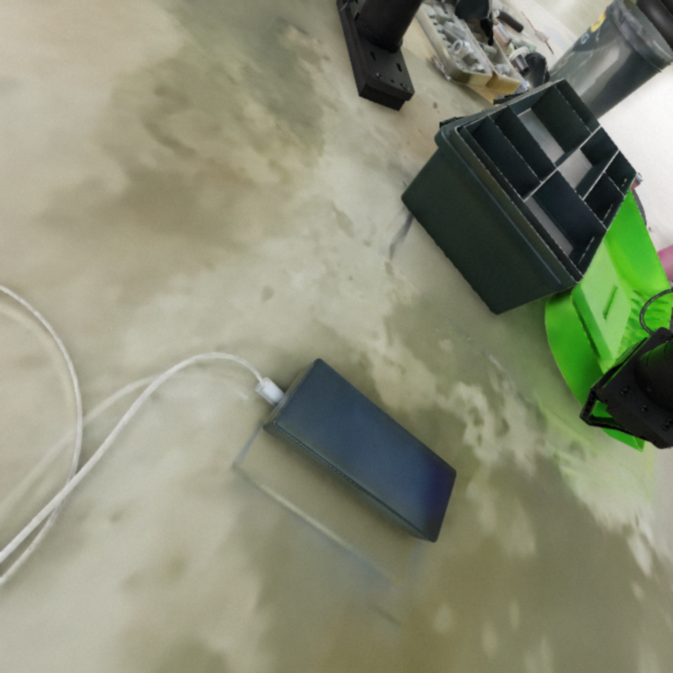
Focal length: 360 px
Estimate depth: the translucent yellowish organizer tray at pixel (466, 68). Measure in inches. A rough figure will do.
Roughly 25 inches from the viewpoint.
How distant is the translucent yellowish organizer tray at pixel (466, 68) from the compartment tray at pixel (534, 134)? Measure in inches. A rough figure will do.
Around 9 inches, point to point.
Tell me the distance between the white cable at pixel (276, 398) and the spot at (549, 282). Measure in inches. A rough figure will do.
It comes to 11 inches.
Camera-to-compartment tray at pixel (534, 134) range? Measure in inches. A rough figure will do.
It's about 20 inches away.
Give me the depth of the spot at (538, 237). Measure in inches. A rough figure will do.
13 inches or so.
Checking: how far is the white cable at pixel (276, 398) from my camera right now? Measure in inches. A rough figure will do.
Approximately 10 inches.
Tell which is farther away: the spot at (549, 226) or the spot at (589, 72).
My answer is the spot at (589, 72).
